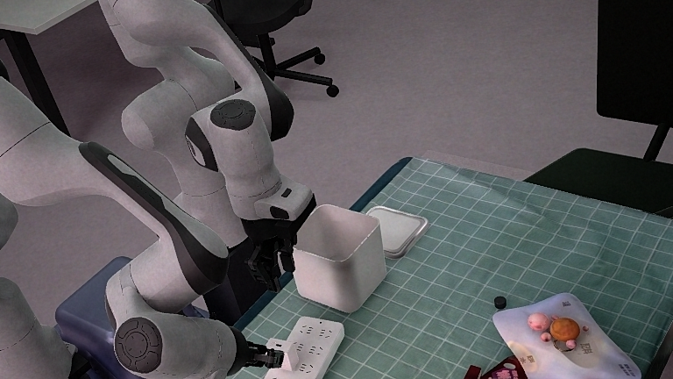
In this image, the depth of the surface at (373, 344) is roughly 1.4 m.
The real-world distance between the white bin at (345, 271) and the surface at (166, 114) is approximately 0.5 m.
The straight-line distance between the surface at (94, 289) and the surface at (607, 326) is 1.0 m.
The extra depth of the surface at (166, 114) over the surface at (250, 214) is 0.3 m.
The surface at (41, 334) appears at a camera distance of 1.4 m.
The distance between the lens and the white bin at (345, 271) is 1.4 m.
